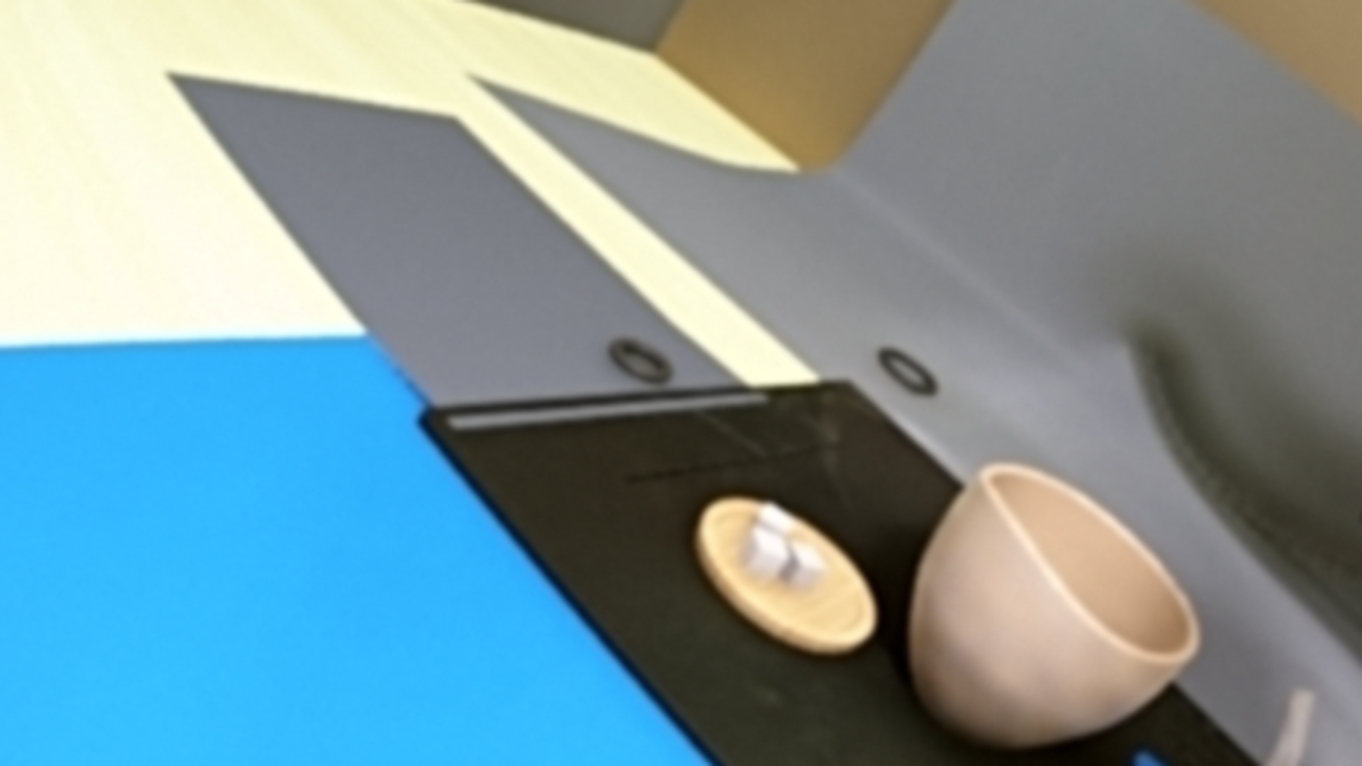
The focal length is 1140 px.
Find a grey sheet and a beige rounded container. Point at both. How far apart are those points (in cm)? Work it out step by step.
Grey sheet: at (455, 207), depth ≈ 44.5 cm
Beige rounded container: at (989, 634), depth ≈ 29.6 cm
Difference in the image plane ≈ 23.8 cm
Depth difference = 44.5 - 29.6 = 14.9 cm
Total distance = sqrt(difference in the image plane^2 + depth difference^2) = sqrt(23.8^2 + 14.9^2) = 28.1 cm
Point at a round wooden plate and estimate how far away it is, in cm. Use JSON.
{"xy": [782, 611], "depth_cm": 32.5}
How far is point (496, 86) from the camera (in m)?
0.61
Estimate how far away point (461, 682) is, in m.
0.24
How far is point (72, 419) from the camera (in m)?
0.23
